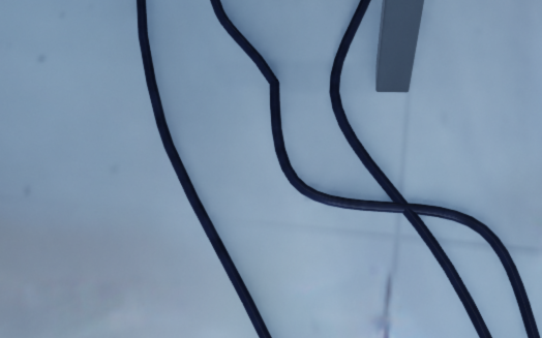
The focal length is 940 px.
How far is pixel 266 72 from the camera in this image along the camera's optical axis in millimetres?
1158

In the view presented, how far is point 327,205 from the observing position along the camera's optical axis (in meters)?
1.089

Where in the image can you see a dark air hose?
(373, 207)

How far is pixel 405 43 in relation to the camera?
104.8 centimetres

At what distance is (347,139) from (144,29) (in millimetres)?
300

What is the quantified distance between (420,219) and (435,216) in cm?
1.9

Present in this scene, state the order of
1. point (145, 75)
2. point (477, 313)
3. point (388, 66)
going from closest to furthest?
point (477, 313), point (388, 66), point (145, 75)

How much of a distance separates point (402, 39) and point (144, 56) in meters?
0.334

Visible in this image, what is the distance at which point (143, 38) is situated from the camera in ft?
3.897

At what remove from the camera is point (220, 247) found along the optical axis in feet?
3.498

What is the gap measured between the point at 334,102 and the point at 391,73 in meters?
0.077

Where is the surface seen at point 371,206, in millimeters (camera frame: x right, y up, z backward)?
(115, -43, -1078)

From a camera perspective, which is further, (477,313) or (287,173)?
(287,173)

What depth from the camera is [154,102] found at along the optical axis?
114.9 centimetres

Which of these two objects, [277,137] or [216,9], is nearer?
[277,137]

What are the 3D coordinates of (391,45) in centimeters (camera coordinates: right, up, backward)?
(13.4, 13.7, -105.3)

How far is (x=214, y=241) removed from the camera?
1.070 m

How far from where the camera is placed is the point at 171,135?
1.135 metres
